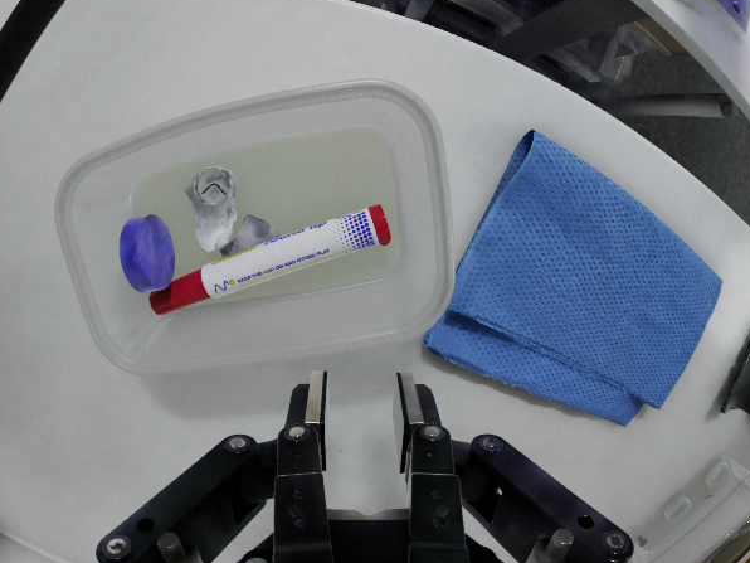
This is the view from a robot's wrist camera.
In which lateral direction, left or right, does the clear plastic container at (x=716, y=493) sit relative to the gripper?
right

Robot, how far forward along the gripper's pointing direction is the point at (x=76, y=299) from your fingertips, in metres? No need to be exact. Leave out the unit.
0.07

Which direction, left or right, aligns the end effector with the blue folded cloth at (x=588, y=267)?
right

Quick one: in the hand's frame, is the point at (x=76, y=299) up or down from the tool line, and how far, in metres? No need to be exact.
0.02 up

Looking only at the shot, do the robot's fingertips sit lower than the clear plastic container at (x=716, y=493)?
nope

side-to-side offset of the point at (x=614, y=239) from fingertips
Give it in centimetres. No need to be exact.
15 to the right

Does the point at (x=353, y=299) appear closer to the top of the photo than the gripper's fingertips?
yep

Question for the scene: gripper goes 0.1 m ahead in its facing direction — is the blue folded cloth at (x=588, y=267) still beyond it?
nope

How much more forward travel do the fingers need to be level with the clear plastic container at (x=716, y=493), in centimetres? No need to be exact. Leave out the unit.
4

